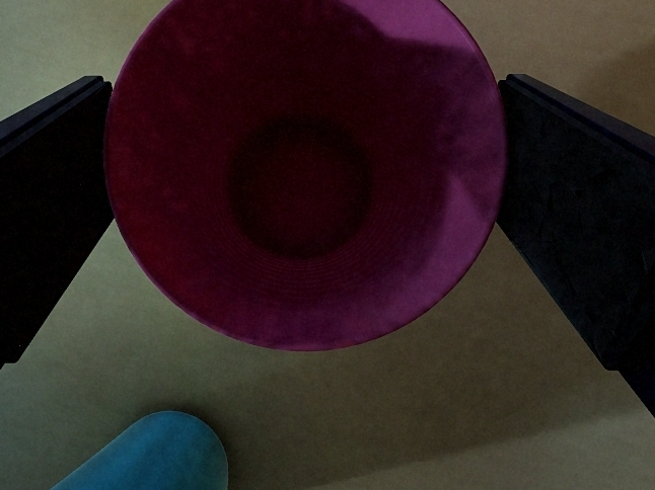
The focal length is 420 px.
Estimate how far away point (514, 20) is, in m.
0.213
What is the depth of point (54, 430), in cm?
21.0
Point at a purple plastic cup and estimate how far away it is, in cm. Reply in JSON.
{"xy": [326, 170], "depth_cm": 16.2}
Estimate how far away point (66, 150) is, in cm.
6.8
